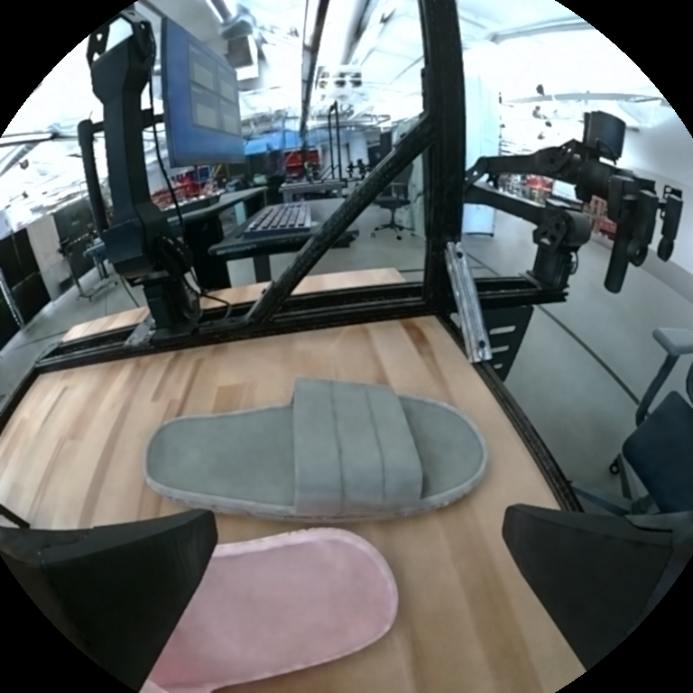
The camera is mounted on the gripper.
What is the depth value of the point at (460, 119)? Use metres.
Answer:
Looks like 0.211 metres.
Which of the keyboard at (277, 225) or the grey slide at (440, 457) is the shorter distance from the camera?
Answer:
The nearer one is the grey slide.
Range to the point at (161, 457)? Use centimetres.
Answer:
The depth is 17.1 centimetres.
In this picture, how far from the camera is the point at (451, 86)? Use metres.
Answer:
Roughly 0.186 metres.
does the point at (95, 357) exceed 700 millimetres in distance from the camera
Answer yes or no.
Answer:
No
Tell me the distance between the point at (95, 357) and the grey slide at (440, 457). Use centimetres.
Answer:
About 47.7 centimetres.
